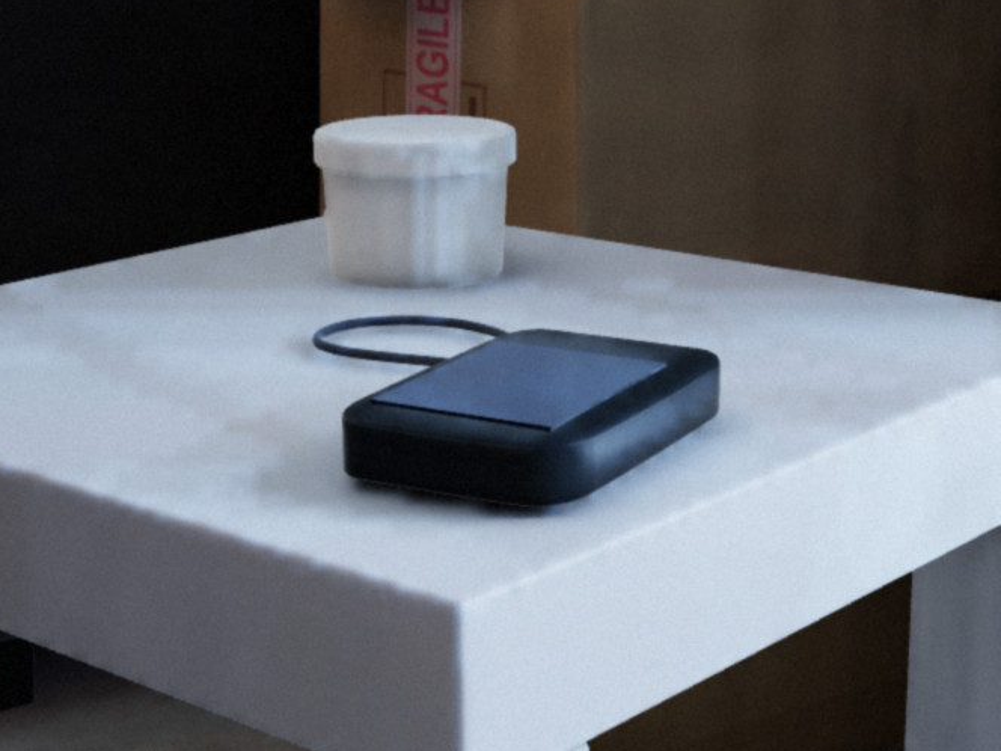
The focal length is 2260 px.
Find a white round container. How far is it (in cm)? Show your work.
Position in the image: (394, 177)
Edges: (325, 202), (506, 202)
Size in the image = 506 - 325 = 181 px
True size ≈ 6.4 cm
Depth = focal length * true size / size in the image = 2260 * 6.4 / 181 = 79.9 cm
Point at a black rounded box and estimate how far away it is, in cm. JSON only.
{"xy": [570, 423], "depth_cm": 54.9}
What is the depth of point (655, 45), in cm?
104.6
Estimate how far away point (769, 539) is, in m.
0.577
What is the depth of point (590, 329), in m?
0.726
